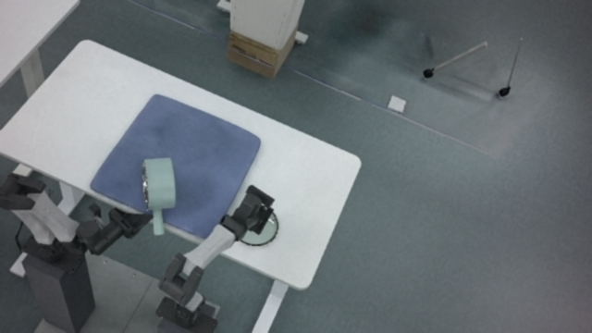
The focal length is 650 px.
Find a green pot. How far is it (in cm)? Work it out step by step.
Pixel: (154, 190)
Endpoints: (156, 159), (163, 233)
Size in the image = √((163 − 156)² + (233 − 159)²) = 74 px
Real size ≈ 25.2 cm
Depth = focal length × real size / size in the image = 650 × 25.2 / 74 = 221.4 cm
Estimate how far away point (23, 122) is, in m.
2.306
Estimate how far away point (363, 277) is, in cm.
304.1
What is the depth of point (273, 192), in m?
2.326
